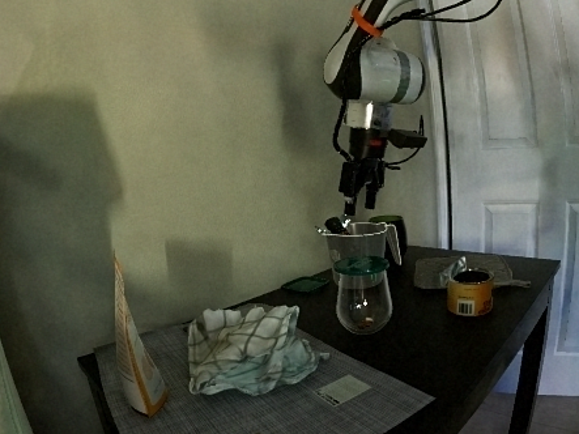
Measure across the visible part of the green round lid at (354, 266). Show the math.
Actual size ~ 8.7 cm
Edges: (333, 268), (389, 263)
Apparent size = sqrt((389 - 333)**2 + (268 - 263)**2) = 56 px
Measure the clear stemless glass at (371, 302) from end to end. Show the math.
Actual size ~ 8.5 cm
Edges: (337, 304), (391, 301)
Apparent size = sqrt((391 - 337)**2 + (304 - 301)**2) = 54 px
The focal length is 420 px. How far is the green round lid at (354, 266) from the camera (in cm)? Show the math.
Depth = focal length * actual size / apparent size = 420 * 8.7 / 56 = 65.2 cm
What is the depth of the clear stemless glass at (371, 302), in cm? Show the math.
Depth = focal length * actual size / apparent size = 420 * 8.5 / 54 = 66.1 cm
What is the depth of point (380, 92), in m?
0.663
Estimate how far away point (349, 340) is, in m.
0.620
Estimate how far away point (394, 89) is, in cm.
66.1
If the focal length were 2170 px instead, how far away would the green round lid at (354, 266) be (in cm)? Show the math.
Depth = focal length * actual size / apparent size = 2170 * 8.7 / 56 = 337.1 cm
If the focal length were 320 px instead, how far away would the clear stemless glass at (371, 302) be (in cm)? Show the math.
Depth = focal length * actual size / apparent size = 320 * 8.5 / 54 = 50.4 cm
